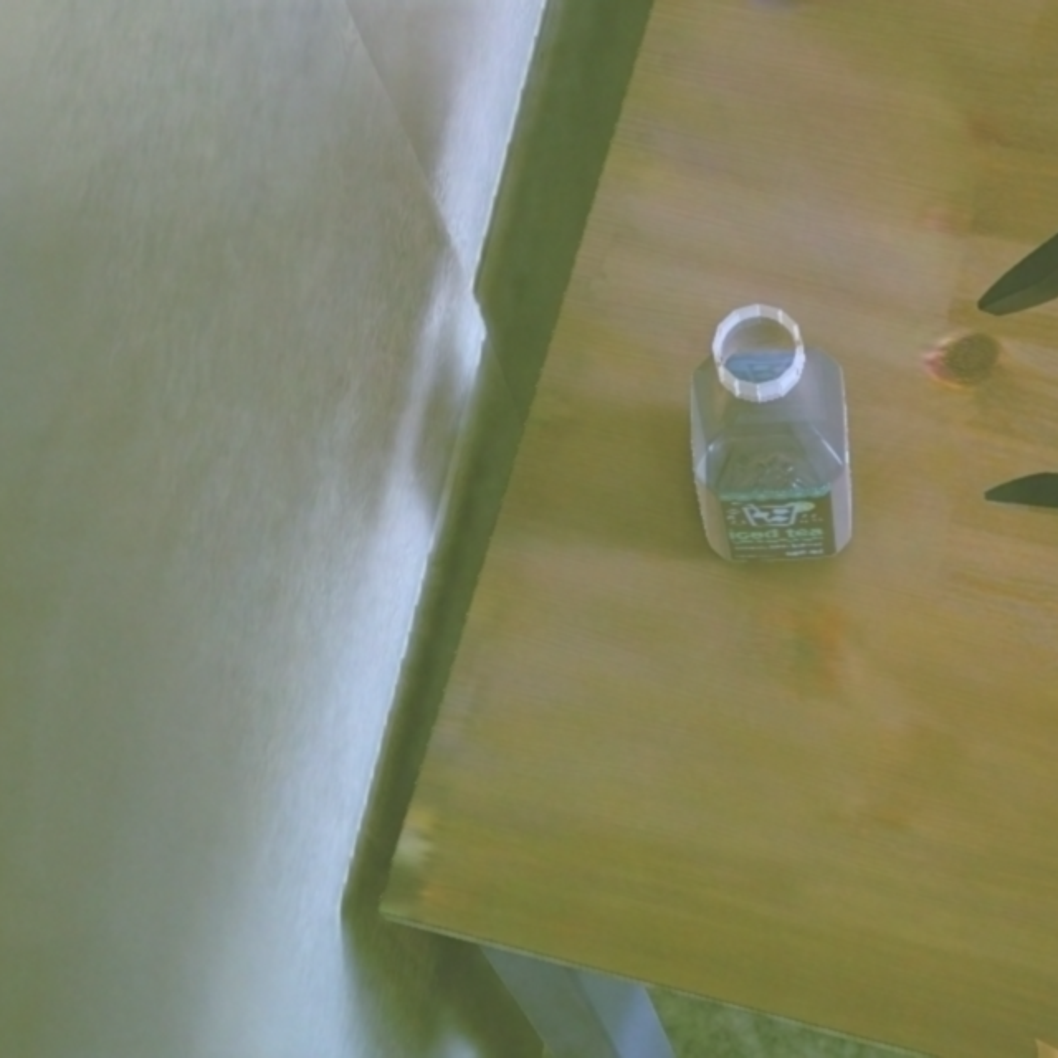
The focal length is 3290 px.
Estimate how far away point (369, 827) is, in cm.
148.1
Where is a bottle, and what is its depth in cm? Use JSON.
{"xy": [752, 395], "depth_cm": 131.7}
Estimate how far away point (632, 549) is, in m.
1.49
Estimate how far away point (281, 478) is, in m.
1.24
